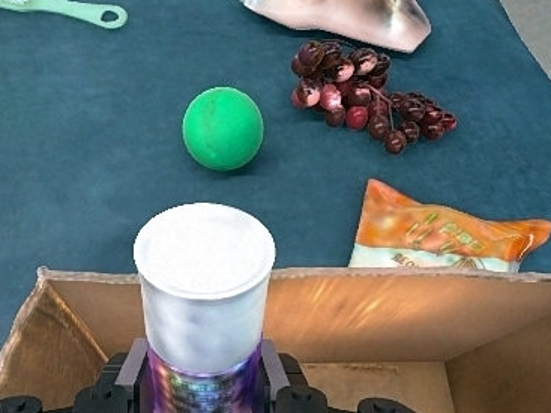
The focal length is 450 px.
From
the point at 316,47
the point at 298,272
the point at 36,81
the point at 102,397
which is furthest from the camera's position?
the point at 36,81

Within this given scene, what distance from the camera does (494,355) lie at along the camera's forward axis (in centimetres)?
26.3

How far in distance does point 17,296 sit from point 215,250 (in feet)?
0.857

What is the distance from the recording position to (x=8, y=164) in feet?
1.162

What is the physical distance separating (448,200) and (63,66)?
0.361 metres

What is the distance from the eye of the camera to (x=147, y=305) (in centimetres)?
10.7

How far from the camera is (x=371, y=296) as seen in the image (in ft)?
0.637

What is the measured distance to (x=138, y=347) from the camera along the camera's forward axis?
0.436 ft

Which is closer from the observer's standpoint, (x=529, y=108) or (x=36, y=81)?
(x=36, y=81)

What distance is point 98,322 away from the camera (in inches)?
7.92

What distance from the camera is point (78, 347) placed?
20.1 cm

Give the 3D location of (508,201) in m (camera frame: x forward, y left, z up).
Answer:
(0.403, -0.189, 0.001)

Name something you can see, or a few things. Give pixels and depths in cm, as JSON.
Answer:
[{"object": "dark red grapes", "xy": [359, 71], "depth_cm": 38.5}, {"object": "pink snack bag", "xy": [353, 11], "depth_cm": 44.9}]

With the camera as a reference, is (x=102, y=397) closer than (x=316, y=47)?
Yes

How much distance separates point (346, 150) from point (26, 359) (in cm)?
31.3

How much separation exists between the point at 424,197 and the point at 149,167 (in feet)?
0.751

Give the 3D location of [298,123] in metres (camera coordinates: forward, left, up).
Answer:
(0.416, -0.017, 0.071)

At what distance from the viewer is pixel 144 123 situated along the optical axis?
393 millimetres
